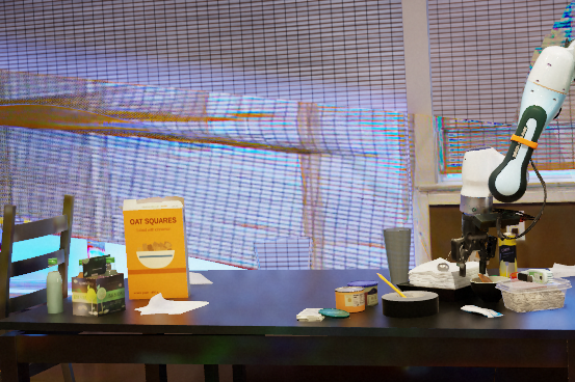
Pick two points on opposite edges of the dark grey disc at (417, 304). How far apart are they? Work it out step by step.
Actual span ≈ 15.4 cm
Edge pixels: (381, 304), (438, 304)
Span in the image = 438 - 381 = 57 px
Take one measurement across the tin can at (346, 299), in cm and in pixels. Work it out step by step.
Actual span ≈ 8.1 cm
Edge pixels: (336, 299), (364, 299)
Span in the image = 364 - 336 = 28 px
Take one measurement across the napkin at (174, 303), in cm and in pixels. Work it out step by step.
Actual span ≈ 18.3 cm
Edge pixels: (148, 303), (208, 303)
Span in the image = 208 - 148 = 60 px
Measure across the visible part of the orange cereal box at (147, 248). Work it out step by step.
Actual span ≈ 19.7 cm
Edge pixels: (126, 250), (186, 245)
Span in the image = √((186 - 126)² + (250 - 245)²) = 60 px
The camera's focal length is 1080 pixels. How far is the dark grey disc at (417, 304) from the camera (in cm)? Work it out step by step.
Depth = focal length × actual span / span in the image = 1080 × 15.4 / 57 = 291.8 cm
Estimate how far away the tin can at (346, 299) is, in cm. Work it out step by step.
Depth = focal length × actual span / span in the image = 1080 × 8.1 / 28 = 312.4 cm
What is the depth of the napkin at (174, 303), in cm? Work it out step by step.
Depth = focal length × actual span / span in the image = 1080 × 18.3 / 60 = 329.4 cm
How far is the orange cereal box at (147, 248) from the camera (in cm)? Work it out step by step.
Depth = focal length × actual span / span in the image = 1080 × 19.7 / 60 = 354.6 cm
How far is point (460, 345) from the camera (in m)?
2.771
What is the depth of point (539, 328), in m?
2.700
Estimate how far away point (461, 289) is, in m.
3.089
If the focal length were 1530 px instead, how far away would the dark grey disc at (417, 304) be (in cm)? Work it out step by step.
Depth = focal length × actual span / span in the image = 1530 × 15.4 / 57 = 413.4 cm
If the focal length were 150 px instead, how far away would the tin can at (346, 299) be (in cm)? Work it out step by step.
Depth = focal length × actual span / span in the image = 150 × 8.1 / 28 = 43.4 cm
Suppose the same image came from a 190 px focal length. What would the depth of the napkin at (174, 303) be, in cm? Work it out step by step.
Depth = focal length × actual span / span in the image = 190 × 18.3 / 60 = 58.0 cm
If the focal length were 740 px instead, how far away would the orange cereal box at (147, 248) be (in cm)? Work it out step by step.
Depth = focal length × actual span / span in the image = 740 × 19.7 / 60 = 243.0 cm
